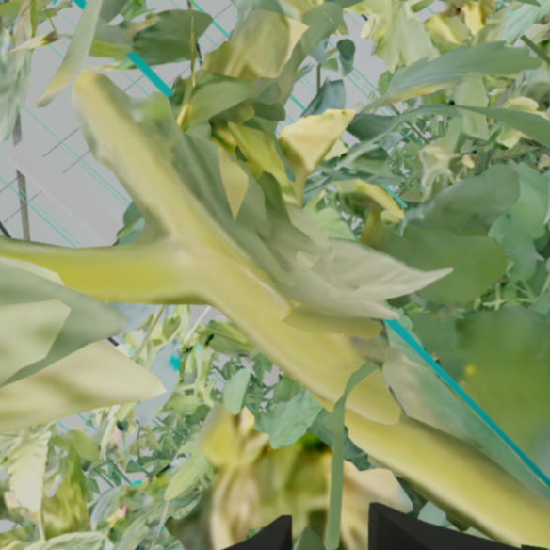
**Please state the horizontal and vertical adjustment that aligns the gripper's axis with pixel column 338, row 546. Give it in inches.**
0.2 in to the right; 1.0 in down

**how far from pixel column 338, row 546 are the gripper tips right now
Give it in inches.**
1.7 in

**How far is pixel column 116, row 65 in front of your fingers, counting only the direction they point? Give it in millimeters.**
60 mm

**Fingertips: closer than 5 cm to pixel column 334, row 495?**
yep

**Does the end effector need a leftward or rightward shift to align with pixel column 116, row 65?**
left

